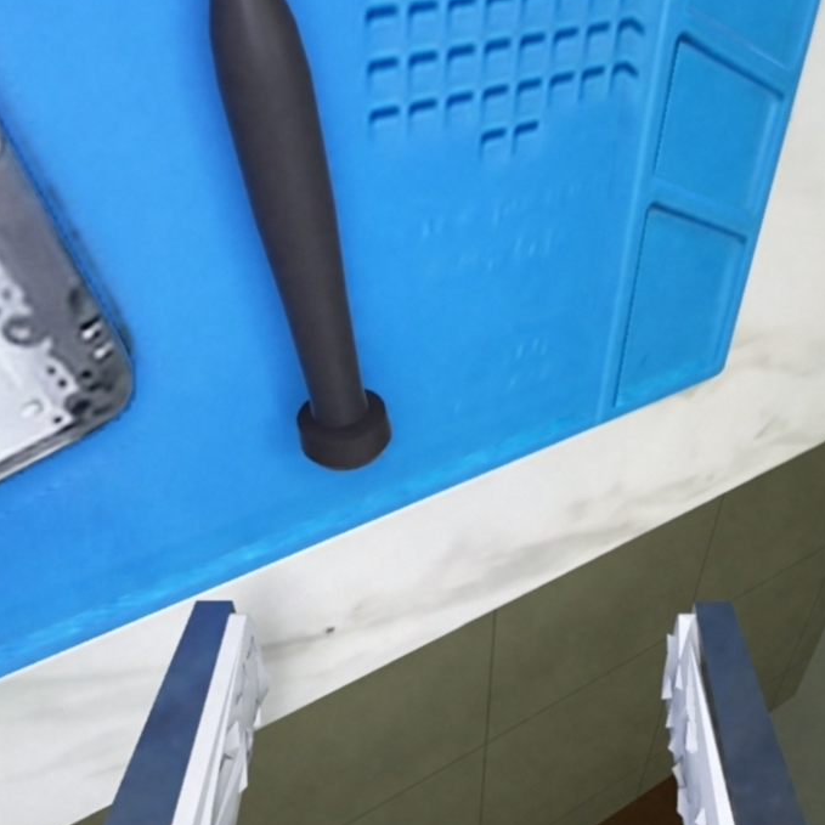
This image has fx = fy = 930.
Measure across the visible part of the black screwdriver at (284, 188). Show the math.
True size ~ 1.4 cm
Edges: (246, 198), (331, 178)
Apparent size = sqrt((331 - 246)**2 + (198 - 178)**2) = 87 px
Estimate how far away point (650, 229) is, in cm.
22.3
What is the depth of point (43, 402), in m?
0.149
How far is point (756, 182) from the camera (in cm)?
23.3
